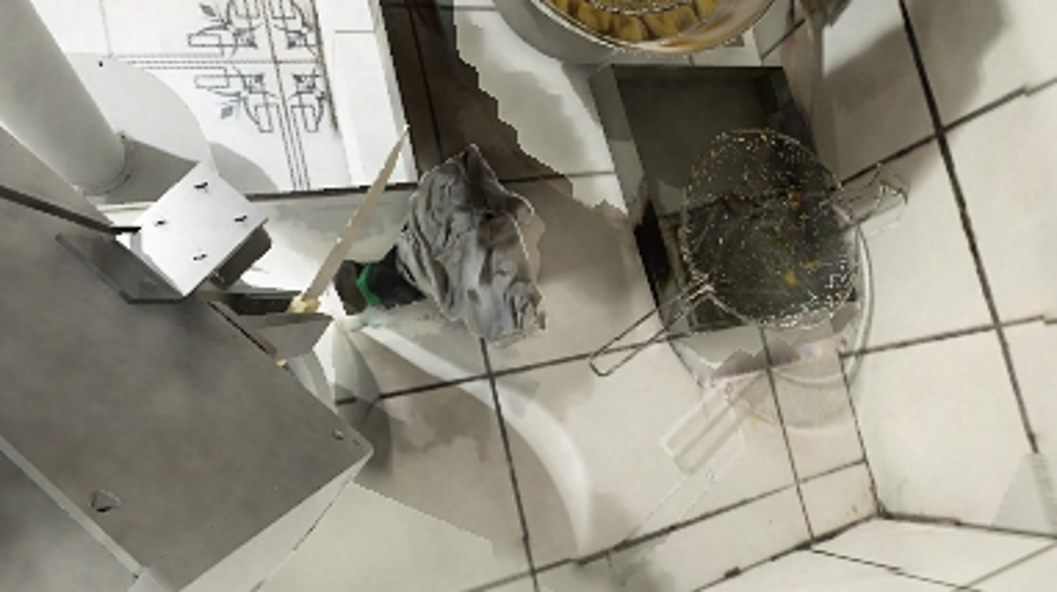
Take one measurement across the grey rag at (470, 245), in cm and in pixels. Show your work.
True size ≈ 29.6 cm
Opposite edges: (417, 187), (544, 326)
Size in pixels = sqrt((544 - 417)^2 + (326 - 187)^2) = 188 px
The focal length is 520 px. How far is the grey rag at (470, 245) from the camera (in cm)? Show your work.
Depth = focal length * true size / size in pixels = 520 * 29.6 / 188 = 81.9 cm
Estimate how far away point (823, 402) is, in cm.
100.8
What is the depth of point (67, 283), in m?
0.124
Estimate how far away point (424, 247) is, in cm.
77.4
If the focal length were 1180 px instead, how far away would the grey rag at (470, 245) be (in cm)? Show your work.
Depth = focal length * true size / size in pixels = 1180 * 29.6 / 188 = 185.8 cm
